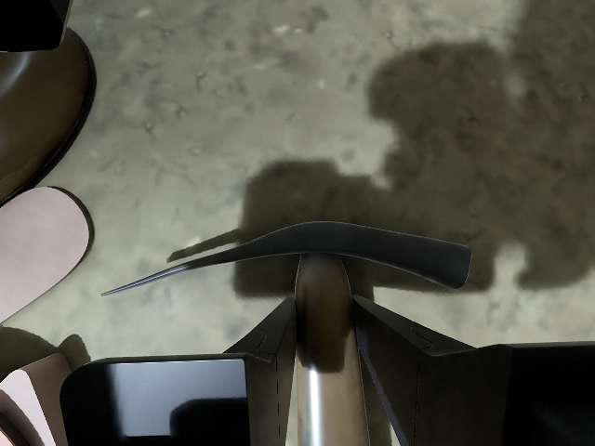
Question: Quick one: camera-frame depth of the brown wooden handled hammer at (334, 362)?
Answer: 8.8 centimetres

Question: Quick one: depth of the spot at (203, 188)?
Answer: 13.4 centimetres

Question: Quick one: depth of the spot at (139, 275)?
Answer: 12.7 centimetres

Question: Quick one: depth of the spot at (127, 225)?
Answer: 13.1 centimetres

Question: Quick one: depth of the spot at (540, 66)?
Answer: 14.8 centimetres

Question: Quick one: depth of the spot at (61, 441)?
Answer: 10.2 centimetres

